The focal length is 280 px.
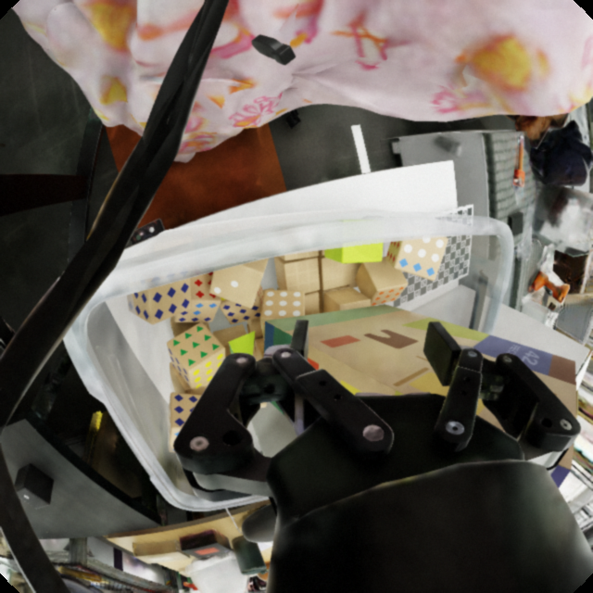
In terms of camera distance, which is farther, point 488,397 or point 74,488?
point 74,488

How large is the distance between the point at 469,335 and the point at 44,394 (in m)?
0.780

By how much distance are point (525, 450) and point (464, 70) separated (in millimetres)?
204

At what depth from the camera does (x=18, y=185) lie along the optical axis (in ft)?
1.083

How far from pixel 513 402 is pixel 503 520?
0.337 feet

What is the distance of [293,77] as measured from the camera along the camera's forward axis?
0.562 feet

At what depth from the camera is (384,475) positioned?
0.061 m

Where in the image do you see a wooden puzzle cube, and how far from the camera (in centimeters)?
[188,354], 31.2 centimeters

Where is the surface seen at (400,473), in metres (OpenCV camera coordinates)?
(0.028, 0.047, 0.061)

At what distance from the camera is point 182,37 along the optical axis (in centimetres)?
9.6

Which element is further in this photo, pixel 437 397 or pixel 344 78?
pixel 344 78

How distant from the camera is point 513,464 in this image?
3.3 cm

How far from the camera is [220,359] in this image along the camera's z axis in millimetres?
334

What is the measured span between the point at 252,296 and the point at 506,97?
307 mm

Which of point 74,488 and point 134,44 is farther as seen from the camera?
point 74,488

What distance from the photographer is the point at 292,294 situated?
1.215 ft

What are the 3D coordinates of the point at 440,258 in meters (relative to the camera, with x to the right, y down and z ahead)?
(0.178, -0.047, 0.312)

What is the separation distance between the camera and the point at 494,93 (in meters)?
0.109
